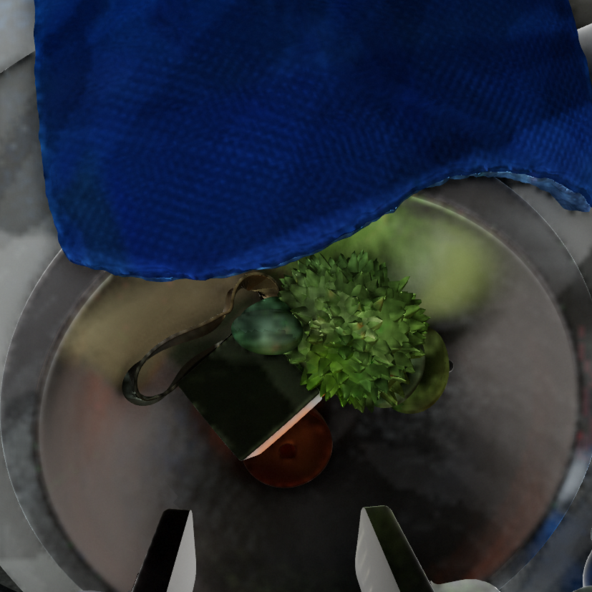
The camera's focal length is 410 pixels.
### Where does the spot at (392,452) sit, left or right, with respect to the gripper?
right

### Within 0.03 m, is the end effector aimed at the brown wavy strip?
no

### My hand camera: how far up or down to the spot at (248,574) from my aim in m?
0.049 m down

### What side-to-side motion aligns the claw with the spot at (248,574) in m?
0.008 m left

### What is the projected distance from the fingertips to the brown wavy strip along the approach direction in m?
0.043 m

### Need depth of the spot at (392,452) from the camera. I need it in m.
0.140 m

